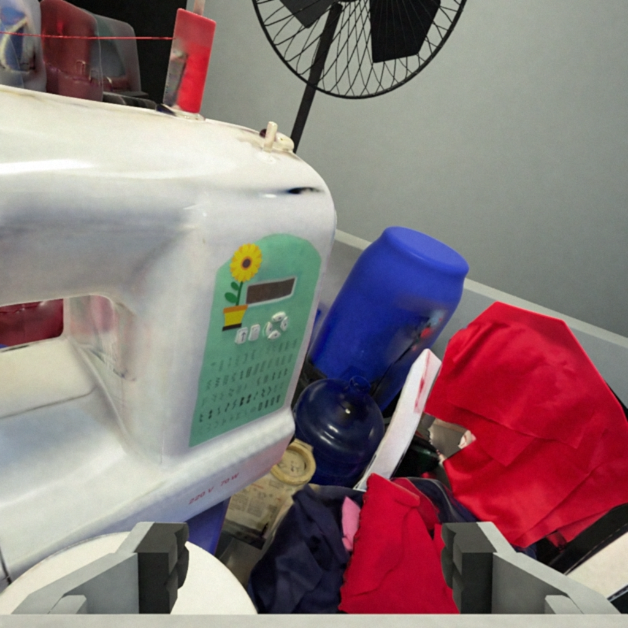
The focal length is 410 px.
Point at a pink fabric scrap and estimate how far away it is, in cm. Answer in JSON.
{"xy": [347, 532], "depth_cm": 67.3}
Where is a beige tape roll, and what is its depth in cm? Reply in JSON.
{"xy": [281, 474], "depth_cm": 86.2}
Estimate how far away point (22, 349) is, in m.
0.351
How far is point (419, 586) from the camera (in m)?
0.615
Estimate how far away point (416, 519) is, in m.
0.694
